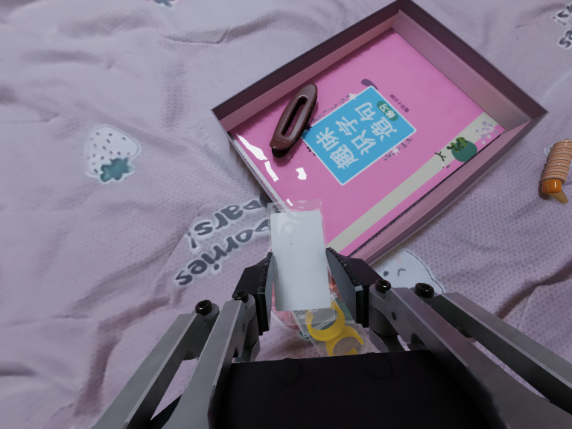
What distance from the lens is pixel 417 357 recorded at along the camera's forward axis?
4.2 centimetres

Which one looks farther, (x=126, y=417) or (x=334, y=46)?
(x=334, y=46)

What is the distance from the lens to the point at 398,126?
242mm

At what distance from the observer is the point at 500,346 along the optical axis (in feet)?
0.127

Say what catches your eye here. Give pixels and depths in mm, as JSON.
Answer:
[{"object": "shallow open box", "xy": [447, 52], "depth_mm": 244}, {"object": "long white card", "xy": [291, 273], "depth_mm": 129}, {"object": "maroon hair clip", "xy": [304, 97], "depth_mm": 233}, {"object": "orange ribbed hair clip", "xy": [560, 171], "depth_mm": 209}]

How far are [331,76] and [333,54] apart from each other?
2.5 centimetres

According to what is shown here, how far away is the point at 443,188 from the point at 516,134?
105 mm

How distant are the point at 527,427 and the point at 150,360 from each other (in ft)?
0.213

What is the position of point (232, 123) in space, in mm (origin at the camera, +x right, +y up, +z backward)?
(-72, 121, -236)

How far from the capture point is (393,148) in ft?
0.774

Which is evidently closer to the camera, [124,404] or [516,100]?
[124,404]

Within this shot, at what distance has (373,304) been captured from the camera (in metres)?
0.068

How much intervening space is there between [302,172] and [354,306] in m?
0.181

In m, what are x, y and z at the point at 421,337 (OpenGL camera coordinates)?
(0.034, -0.031, -0.045)

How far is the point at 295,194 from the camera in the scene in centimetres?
22.5

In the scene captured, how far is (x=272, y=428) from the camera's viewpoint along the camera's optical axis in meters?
0.031

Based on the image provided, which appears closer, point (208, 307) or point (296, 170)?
point (208, 307)

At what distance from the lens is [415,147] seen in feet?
0.774
